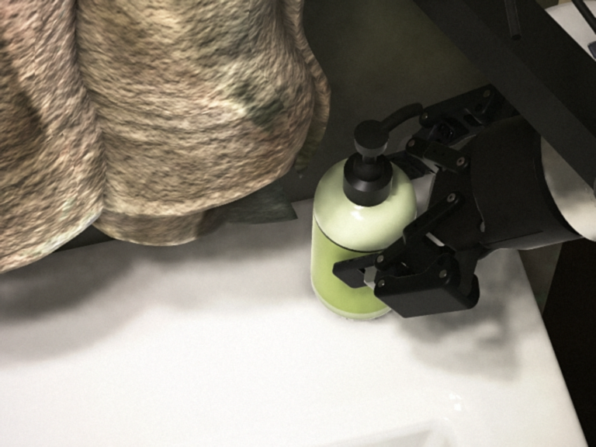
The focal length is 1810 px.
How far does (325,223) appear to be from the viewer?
107.7cm

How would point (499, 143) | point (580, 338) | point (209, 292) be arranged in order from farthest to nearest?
point (580, 338) → point (209, 292) → point (499, 143)

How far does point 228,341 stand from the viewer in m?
1.150

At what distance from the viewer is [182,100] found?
903 millimetres

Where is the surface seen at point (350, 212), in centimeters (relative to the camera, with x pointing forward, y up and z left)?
(106.7, 0.7, -3.1)

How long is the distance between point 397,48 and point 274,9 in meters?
0.196

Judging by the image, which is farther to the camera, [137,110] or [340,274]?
[340,274]

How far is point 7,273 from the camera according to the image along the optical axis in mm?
1173

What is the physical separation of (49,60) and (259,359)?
1.081 feet

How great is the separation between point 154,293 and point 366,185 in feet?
0.616

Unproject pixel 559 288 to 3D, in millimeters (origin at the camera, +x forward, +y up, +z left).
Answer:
(2182, -78, -315)

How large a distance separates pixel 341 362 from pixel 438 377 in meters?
0.061

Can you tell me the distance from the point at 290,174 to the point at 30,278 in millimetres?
181

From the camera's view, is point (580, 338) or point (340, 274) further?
point (580, 338)

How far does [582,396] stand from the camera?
2.111m

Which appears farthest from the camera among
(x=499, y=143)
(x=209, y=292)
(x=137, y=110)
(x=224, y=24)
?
(x=209, y=292)

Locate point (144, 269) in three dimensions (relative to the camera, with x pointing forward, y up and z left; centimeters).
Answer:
(117.5, -3.0, 9.9)

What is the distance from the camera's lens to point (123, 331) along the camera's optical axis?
3.782 ft

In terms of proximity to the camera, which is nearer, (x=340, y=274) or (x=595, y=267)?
(x=340, y=274)

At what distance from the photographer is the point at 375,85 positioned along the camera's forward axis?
1110 mm

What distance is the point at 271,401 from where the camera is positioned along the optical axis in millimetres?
1130

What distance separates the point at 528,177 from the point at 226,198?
16.4 centimetres

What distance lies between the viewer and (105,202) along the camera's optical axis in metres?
1.000
